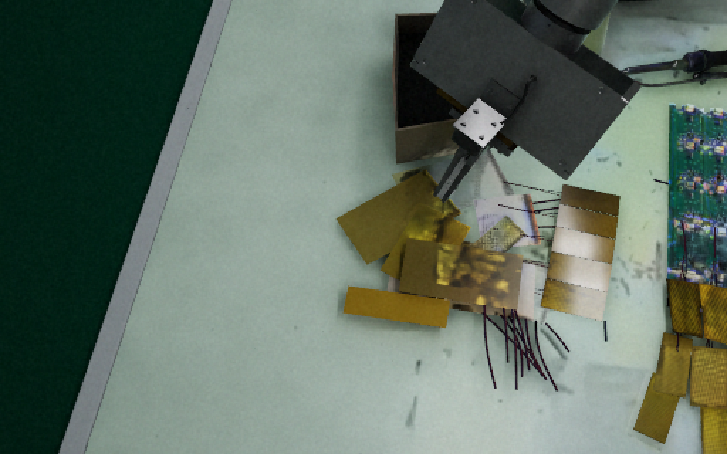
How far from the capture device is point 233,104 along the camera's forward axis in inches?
29.17

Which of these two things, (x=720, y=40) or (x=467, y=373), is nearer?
(x=467, y=373)

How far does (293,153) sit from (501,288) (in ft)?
0.780

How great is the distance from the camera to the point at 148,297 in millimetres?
646

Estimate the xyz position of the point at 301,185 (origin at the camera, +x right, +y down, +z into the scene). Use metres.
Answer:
(-0.058, -0.039, 0.693)

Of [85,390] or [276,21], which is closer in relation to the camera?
[85,390]

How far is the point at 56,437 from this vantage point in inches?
23.55

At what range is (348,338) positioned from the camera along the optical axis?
620 millimetres

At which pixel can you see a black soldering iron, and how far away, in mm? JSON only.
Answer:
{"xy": [696, 61], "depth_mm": 714}

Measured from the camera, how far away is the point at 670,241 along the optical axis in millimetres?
644

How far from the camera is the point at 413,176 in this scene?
68.5 centimetres

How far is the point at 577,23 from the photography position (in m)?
0.487

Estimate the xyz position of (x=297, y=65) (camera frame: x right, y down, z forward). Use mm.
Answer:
(-68, -165, 760)

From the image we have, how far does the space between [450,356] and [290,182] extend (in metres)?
0.222

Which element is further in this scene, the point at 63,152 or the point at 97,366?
the point at 63,152

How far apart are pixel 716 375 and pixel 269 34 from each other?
20.97 inches

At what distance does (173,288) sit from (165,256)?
1.34 inches

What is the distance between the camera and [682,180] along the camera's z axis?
0.672 metres
